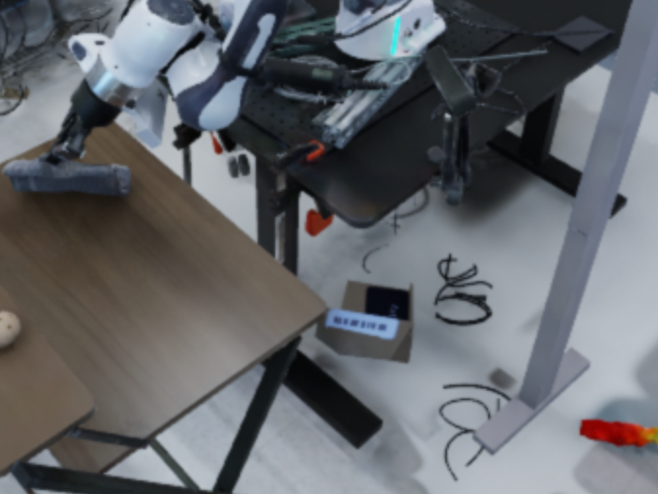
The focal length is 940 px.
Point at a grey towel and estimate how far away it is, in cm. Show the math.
Position in the image: (118, 178)
Edge pixels: (2, 171), (130, 177)
Apparent size = sqrt((130 - 2)^2 + (177 - 171)^2) = 128 px
Real size ≈ 21.7 cm
Distance = focal length * real size / apparent size = 940 * 21.7 / 128 = 159.4 cm
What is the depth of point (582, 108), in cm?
300.5
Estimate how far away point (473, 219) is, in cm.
261.0
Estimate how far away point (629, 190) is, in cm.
271.5
